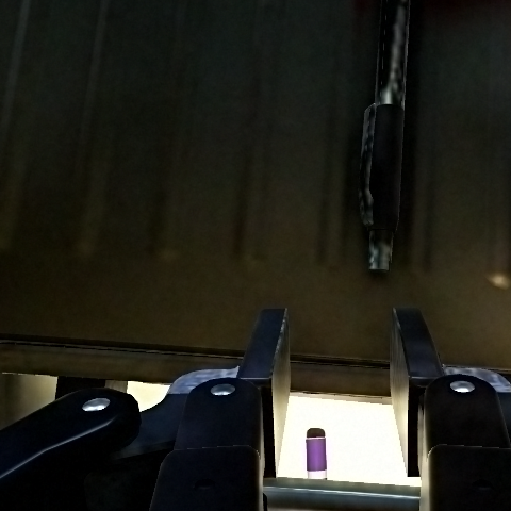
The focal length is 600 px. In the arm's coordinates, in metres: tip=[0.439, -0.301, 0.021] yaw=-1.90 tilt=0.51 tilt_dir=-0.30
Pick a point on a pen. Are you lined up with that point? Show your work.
Pen: at (388, 119)
Spot straight below the gripper: (344, 356)
Error right in the picture ≈ 0.014 m
Error up in the picture ≈ 0.078 m
Picture right, in the arm's axes = (cos(yaw), sin(yaw)) = (cos(-1.90), sin(-1.90)) = (-0.323, -0.946)
Picture up, in the arm's axes = (-sin(yaw), cos(yaw)) = (0.946, -0.323)
Move = error right × picture right + error up × picture up = 0.014 × (-0.323, -0.946) + 0.078 × (0.946, -0.323) = (0.069, -0.038) m
New position = tip + move = (0.439, -0.301) + (0.069, -0.038) = (0.508, -0.339) m
Length of the move = √(0.069² + (-0.038)²) = 0.079 m
Lined up (within 0.02 m)? 0.079 ≥ 0.02, so no
